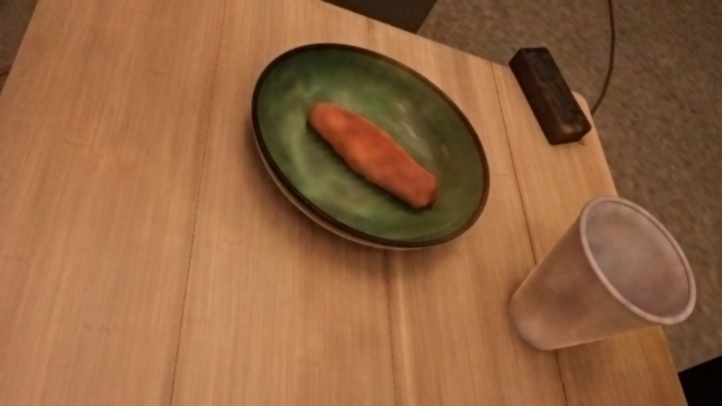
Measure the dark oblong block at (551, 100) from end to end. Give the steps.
Physical size: about 12.7 cm
Edge pixels: (521, 48), (574, 141)
Apparent size = sqrt((574 - 521)^2 + (141 - 48)^2) = 107 px
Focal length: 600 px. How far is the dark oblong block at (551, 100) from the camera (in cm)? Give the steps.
Distance = focal length * physical size / apparent size = 600 * 12.7 / 107 = 71.2 cm
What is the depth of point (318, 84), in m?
0.536
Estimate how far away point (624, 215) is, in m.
0.472
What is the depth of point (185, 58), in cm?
51.6
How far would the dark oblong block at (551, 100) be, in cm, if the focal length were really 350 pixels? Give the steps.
Distance = focal length * physical size / apparent size = 350 * 12.7 / 107 = 41.5 cm
